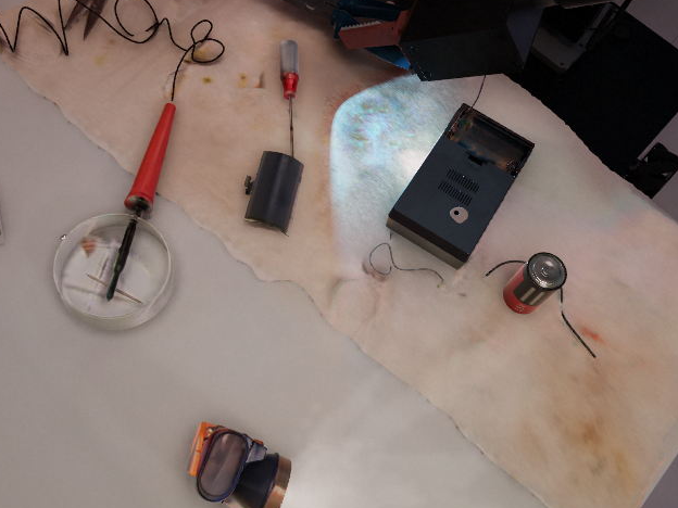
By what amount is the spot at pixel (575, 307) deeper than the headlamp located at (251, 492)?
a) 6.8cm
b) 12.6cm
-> b)
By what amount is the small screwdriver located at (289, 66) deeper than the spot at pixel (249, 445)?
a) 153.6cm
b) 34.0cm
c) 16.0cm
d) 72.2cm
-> c)
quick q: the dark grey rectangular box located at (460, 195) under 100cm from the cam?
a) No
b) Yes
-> b)
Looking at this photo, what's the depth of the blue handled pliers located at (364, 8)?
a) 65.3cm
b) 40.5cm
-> a)
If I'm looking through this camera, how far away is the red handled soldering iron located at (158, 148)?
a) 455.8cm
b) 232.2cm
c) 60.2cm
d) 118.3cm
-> c)
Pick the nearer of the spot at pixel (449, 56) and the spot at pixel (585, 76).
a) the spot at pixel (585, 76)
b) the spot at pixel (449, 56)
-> b)
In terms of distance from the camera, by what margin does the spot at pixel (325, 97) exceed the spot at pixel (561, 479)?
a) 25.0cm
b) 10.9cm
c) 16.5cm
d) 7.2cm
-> b)
